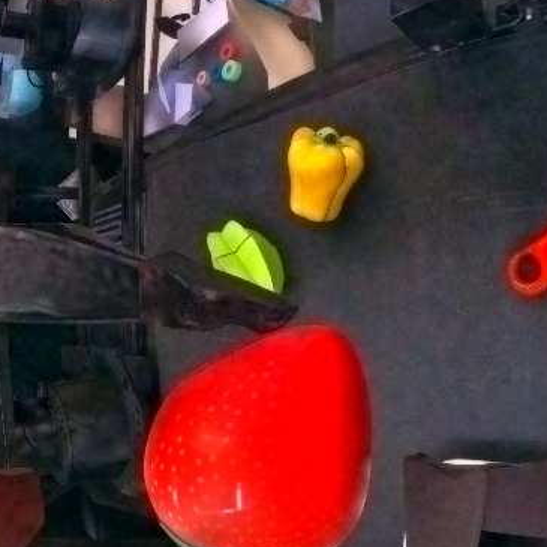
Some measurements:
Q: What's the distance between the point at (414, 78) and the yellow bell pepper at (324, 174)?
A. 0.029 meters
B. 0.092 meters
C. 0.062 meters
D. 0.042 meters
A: B. 0.092 meters
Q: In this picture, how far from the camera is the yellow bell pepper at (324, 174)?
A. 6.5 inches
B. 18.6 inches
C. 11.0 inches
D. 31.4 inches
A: C. 11.0 inches
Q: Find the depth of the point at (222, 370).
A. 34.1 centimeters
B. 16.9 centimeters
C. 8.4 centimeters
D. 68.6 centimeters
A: C. 8.4 centimeters
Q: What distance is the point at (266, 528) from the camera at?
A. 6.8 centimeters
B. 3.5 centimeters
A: A. 6.8 centimeters
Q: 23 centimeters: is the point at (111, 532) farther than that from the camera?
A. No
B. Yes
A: A. No
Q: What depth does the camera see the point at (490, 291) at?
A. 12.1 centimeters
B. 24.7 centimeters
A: B. 24.7 centimeters
